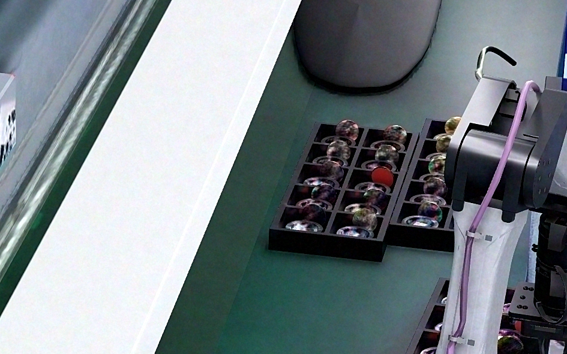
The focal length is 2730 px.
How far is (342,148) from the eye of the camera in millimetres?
3585

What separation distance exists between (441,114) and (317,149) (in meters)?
0.255

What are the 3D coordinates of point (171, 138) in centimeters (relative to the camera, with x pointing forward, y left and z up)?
(149.8, 6.2, 2.1)

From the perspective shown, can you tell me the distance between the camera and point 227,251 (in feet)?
11.011

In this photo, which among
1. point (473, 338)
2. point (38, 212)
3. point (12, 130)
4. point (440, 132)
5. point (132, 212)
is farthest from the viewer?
point (440, 132)

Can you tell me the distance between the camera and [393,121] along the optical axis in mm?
3748

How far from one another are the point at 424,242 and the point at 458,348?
2.489ft

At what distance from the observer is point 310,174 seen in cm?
353.6

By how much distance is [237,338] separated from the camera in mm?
3143

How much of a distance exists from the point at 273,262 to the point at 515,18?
3.095 feet

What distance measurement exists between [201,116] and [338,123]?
2.211 m

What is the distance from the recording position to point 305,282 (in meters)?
3.283

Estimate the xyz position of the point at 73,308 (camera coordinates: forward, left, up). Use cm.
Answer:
(130.6, 10.1, -6.3)

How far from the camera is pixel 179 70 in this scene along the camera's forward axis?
1.588 metres

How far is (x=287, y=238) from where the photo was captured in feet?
10.991

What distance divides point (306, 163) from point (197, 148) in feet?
6.720

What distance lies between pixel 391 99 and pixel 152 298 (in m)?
2.514

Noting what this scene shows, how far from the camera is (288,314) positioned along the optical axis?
3.204 meters

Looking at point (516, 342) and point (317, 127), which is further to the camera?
point (317, 127)

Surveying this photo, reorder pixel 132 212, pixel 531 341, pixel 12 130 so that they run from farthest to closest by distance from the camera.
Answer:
pixel 12 130
pixel 531 341
pixel 132 212

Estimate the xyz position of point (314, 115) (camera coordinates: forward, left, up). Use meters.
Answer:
(3.755, -0.043, 0.084)

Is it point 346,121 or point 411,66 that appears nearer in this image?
point 346,121

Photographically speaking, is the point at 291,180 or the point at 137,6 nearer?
the point at 291,180
